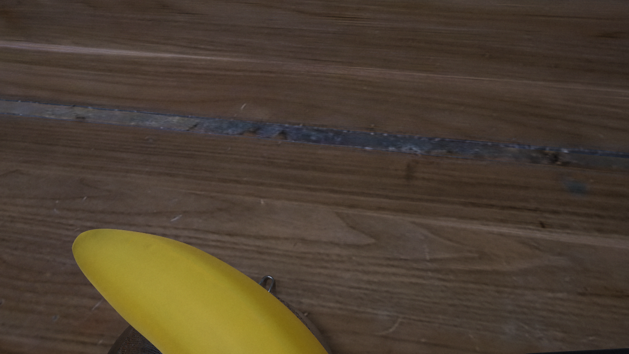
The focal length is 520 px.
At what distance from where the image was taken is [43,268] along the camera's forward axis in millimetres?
377

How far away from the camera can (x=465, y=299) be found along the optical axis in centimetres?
33.7

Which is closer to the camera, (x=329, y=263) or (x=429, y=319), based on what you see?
(x=429, y=319)

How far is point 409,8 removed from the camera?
0.572 meters

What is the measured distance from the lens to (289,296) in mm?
347

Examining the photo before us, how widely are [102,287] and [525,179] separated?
1.075ft

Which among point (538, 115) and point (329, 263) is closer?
point (329, 263)

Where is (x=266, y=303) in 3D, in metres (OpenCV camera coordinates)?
(-0.014, 0.038, 0.156)

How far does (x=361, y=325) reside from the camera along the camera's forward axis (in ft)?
1.083

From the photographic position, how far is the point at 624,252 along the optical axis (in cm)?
35.1

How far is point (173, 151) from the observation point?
449mm

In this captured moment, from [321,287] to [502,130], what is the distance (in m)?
0.209

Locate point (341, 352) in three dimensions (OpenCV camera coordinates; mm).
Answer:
(16, 108, 319)

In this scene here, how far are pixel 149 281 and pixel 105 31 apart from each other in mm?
504

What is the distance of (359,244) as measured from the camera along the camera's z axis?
37.1cm

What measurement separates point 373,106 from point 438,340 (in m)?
0.222

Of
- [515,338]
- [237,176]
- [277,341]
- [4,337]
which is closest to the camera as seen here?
[277,341]

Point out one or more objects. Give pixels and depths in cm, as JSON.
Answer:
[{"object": "yellow banana", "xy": [127, 270], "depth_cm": 16.6}]
